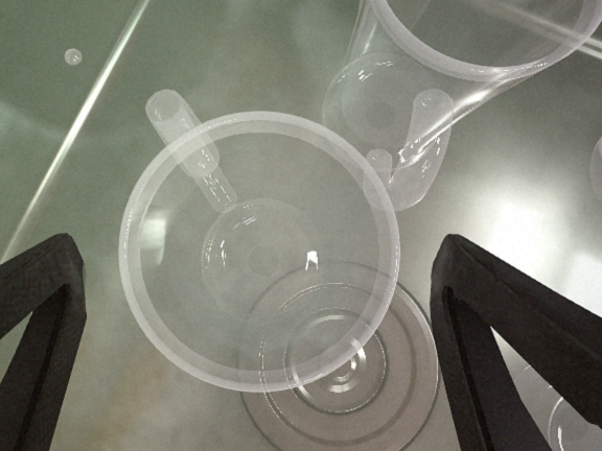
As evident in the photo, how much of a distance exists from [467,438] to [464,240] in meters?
0.041

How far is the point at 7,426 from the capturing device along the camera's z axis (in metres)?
0.070

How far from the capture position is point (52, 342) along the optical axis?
8.0cm

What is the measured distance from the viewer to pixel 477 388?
83 millimetres

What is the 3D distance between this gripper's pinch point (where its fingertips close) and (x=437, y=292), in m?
0.044

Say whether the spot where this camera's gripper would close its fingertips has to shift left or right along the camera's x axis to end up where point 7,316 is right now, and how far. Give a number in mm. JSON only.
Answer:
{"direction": "left", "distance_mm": 41}

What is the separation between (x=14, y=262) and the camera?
2.80 inches

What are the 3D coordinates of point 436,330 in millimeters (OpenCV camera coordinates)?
(31, 25, 95)

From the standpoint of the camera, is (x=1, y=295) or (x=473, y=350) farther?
(x=473, y=350)

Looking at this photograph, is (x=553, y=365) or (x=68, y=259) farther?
(x=68, y=259)

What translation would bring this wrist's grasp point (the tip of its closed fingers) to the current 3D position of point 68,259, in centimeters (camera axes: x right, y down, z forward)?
(-4.3, 0.0, -0.9)

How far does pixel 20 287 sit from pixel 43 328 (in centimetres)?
1.8

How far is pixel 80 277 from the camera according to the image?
9.2 cm

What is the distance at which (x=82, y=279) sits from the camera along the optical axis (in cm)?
9.2

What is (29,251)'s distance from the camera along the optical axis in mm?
77

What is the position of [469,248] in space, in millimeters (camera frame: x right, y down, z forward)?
(36, 5, 88)

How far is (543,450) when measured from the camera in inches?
3.10

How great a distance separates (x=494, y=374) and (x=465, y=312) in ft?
0.044

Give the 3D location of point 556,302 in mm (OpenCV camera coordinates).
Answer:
(42, 13, 68)

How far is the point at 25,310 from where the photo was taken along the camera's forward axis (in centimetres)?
6.9

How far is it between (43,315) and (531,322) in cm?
9.6

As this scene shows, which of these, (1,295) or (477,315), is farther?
(477,315)
